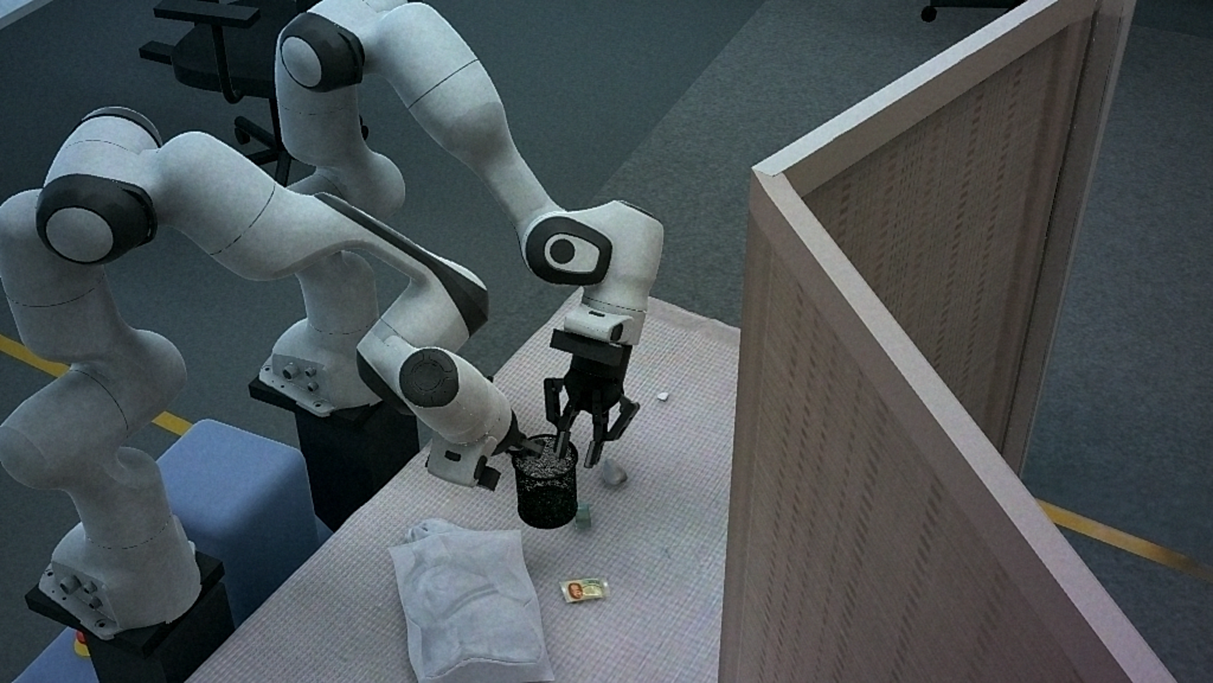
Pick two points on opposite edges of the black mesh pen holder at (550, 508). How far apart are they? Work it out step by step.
Actual size ≈ 13.1 cm
Opposite edges: (544, 433), (544, 530)
Size in the image = 530 - 433 = 97 px
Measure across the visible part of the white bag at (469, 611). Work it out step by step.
Actual size ≈ 18.0 cm
Opposite edges: (406, 624), (537, 598)
Size in the image = √((537 - 406)² + (624 - 598)²) = 134 px
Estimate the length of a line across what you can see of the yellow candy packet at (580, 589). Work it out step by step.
Actual size ≈ 6.5 cm
Opposite edges: (562, 592), (608, 586)
Size in the image = √((608 - 562)² + (592 - 586)²) = 46 px
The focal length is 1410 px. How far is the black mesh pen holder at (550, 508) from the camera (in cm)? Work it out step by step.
Distance = focal length × actual size / size in the image = 1410 × 13.1 / 97 = 190.4 cm
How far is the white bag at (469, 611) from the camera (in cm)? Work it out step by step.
Distance = focal length × actual size / size in the image = 1410 × 18.0 / 134 = 189.4 cm
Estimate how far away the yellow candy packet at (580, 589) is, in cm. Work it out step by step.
Distance = focal length × actual size / size in the image = 1410 × 6.5 / 46 = 199.2 cm
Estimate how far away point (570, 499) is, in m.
1.912
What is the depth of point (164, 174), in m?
1.501
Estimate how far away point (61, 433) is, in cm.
164.7
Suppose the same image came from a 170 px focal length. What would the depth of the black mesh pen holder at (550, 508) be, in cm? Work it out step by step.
Distance = focal length × actual size / size in the image = 170 × 13.1 / 97 = 23.0 cm
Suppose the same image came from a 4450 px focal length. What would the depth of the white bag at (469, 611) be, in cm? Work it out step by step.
Distance = focal length × actual size / size in the image = 4450 × 18.0 / 134 = 597.8 cm
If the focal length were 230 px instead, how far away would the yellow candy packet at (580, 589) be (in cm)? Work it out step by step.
Distance = focal length × actual size / size in the image = 230 × 6.5 / 46 = 32.5 cm
